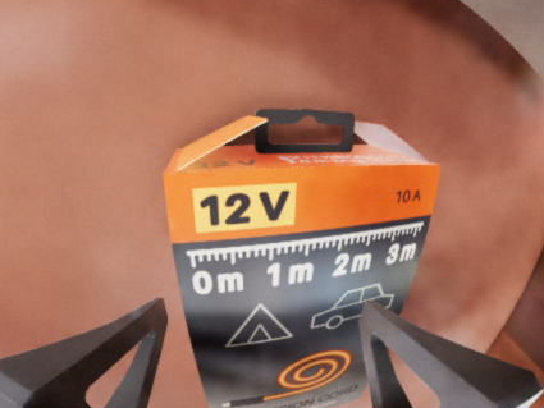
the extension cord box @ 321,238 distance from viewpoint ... 0.091 m
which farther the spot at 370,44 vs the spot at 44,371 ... The spot at 370,44
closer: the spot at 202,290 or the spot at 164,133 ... The spot at 202,290
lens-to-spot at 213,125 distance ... 0.116 m
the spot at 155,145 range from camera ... 0.112 m
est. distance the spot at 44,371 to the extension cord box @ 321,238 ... 0.092 m
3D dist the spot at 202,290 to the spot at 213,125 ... 0.072 m
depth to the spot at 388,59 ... 0.125 m
